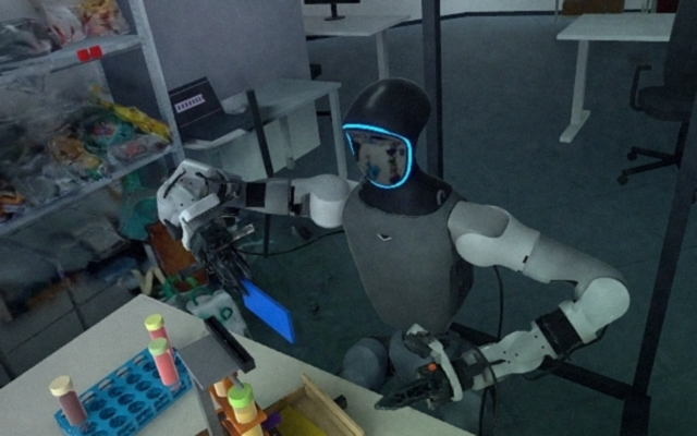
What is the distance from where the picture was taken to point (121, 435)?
0.89 m

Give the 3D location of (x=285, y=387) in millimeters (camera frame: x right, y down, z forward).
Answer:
(-114, 307, 967)

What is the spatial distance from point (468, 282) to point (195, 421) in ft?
1.76

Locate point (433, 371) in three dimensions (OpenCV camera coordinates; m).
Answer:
(0.125, 0.223, 0.778)

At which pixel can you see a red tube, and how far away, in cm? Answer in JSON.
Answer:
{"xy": [162, 362], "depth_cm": 93.0}

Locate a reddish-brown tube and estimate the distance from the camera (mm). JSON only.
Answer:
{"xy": [73, 414], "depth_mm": 886}

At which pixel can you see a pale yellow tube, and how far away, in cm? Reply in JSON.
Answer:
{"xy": [244, 414], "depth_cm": 70.4}

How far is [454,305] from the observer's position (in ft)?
3.04

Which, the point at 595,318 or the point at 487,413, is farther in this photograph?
the point at 487,413

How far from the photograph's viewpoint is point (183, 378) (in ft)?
3.18

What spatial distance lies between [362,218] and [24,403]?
0.73 metres

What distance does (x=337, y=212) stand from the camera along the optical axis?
3.058ft

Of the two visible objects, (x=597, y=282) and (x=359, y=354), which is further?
(x=359, y=354)

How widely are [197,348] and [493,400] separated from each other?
0.60 m

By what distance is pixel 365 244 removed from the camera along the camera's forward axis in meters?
0.90

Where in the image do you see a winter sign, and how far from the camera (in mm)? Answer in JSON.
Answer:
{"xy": [270, 316], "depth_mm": 670}

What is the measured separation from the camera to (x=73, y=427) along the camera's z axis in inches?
35.18

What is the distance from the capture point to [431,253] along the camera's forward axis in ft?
2.75

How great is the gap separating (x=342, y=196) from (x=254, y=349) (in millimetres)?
376

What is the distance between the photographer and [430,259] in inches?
33.27

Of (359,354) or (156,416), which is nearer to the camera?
(156,416)
